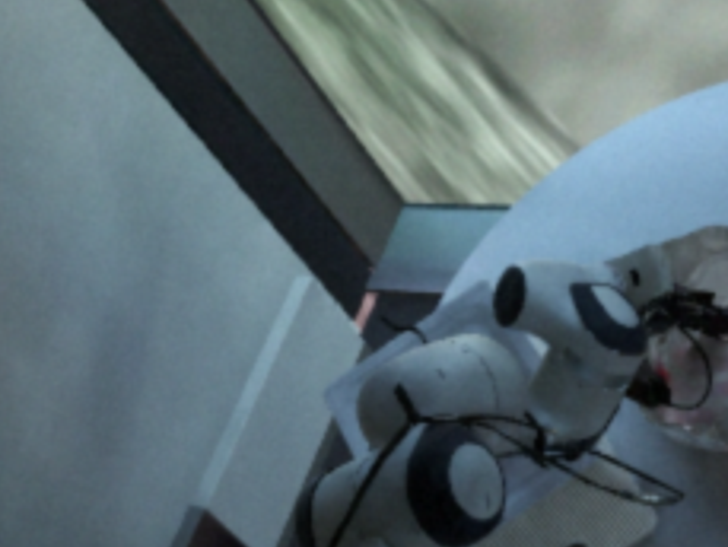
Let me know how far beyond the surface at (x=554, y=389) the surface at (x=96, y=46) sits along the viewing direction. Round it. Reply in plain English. From the viewpoint, the surface at (x=96, y=46) is farther than the surface at (x=554, y=389) by approximately 1.1m.
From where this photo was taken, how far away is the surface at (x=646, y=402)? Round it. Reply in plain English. Relative to the camera, the surface at (x=646, y=402) sits at a depth of 2.0m.
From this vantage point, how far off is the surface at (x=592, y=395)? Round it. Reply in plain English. Along the camera's viewing axis, the surface at (x=592, y=395) is 1.9m out.
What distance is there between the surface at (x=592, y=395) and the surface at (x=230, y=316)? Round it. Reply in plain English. The estimated distance from the surface at (x=230, y=316) to the surface at (x=592, y=395) is 1.5m.
